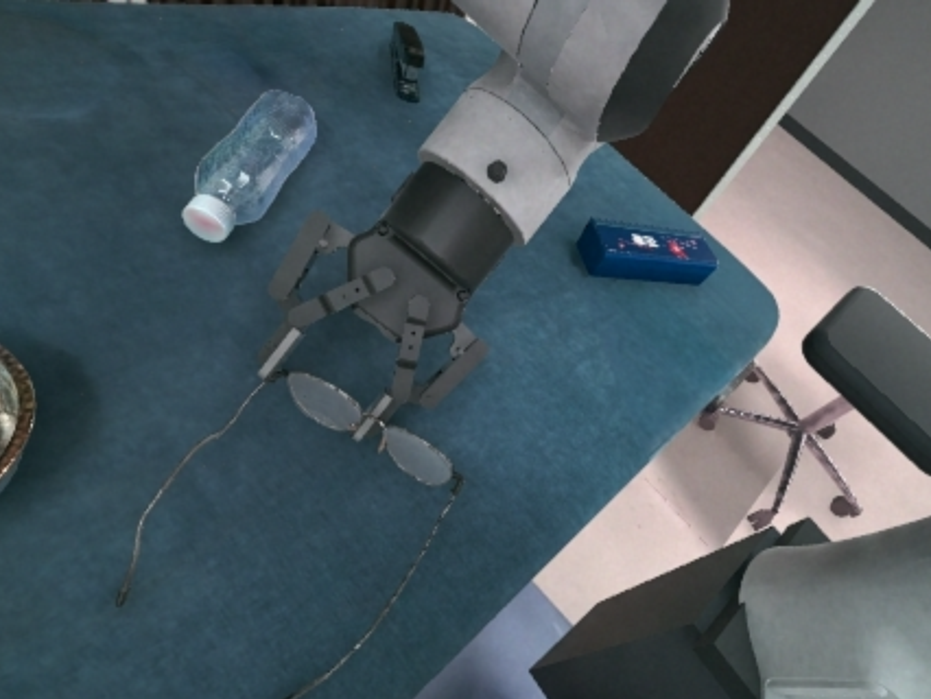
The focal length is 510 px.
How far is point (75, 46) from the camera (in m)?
0.473
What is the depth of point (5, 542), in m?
0.263
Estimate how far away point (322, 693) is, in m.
0.276
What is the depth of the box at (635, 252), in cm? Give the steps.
True size ≈ 16.8 cm
Edges: (575, 244), (716, 264)
Apparent size = √((716 − 575)² + (264 − 244)²) = 142 px
Distance = focal length × true size ÷ apparent size = 510 × 16.8 ÷ 142 = 60.3 cm
